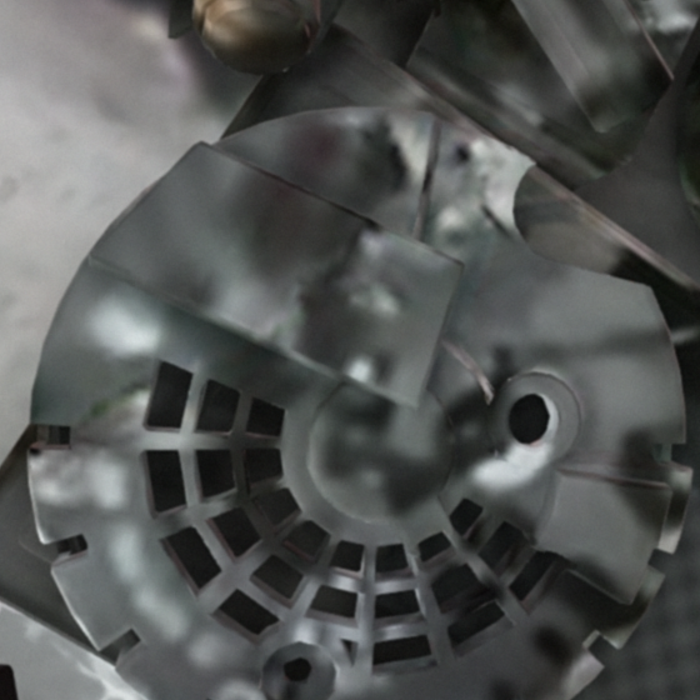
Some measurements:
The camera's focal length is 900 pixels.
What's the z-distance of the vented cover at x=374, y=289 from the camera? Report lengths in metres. Approximately 0.137 metres.
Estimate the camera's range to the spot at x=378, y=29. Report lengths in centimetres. Its depth is about 22.0 centimetres.
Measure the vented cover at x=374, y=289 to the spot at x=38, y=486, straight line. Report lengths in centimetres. I'd say 5.9 centimetres.
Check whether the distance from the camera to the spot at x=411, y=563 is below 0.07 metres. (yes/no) no
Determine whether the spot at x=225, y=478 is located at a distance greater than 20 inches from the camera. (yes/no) no
